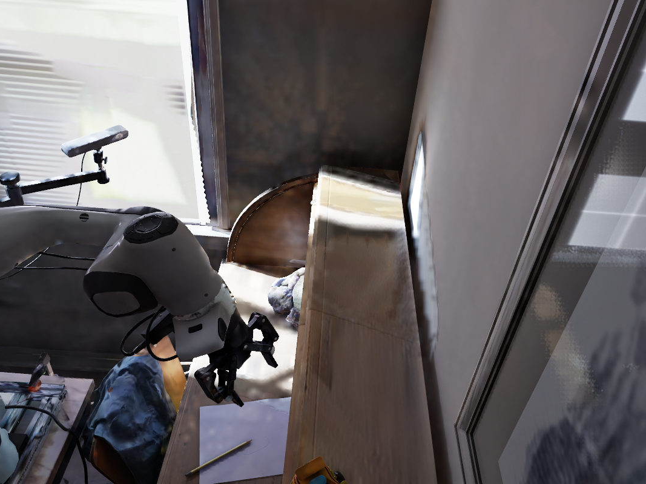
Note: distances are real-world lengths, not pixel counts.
Q1. Length of the straight line joining the spot at 88,140 and the spot at 534,477? Round it.
A1. Straight line: 130 centimetres.

Q2. Is the spot at 534,477 nearer than 120 centimetres to the camera or not? Write 1 for yes and 0 for no.
A2. 1

Q3. Tell me the distance between the camera and the spot at 563,433. Round it.
A3. It's about 50 centimetres away.

Q4. What is the depth value of the spot at 88,140? Round it.
A4. It's 143 centimetres away.

